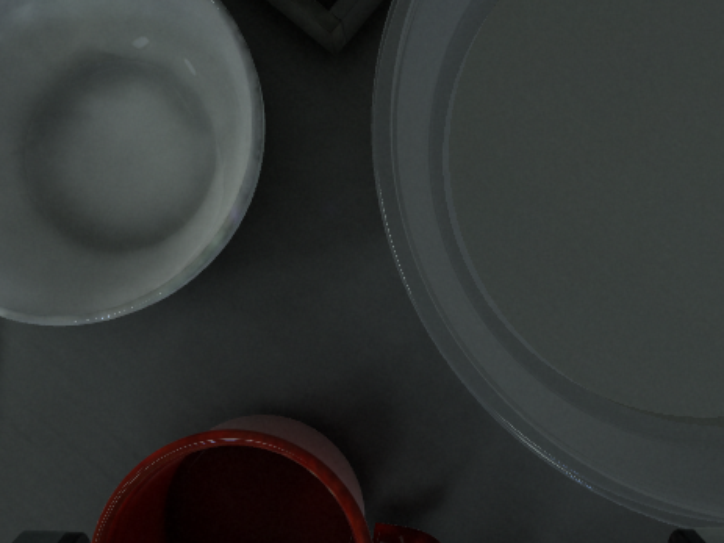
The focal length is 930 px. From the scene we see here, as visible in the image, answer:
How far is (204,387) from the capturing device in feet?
1.227

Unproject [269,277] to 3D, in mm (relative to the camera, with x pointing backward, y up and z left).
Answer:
(-374, -2, 37)

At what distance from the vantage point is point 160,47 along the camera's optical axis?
0.356m

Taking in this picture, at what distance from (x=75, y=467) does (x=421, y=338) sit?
0.148 meters

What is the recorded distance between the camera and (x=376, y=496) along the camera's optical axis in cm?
37.1

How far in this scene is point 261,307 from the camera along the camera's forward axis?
0.374 metres

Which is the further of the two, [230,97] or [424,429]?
[424,429]

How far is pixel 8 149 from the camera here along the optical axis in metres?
0.361

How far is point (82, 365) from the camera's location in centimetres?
37.5

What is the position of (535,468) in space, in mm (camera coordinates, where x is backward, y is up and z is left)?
(-370, -78, -69)

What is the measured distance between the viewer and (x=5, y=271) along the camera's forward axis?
0.327 m

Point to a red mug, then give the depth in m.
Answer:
[249, 531], 0.370 m

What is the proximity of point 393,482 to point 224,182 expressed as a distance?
13.6 centimetres

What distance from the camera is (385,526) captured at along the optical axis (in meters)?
0.356

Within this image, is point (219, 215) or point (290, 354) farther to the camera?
point (290, 354)

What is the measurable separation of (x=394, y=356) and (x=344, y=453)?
4.4 centimetres

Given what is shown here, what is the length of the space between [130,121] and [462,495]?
0.655 feet
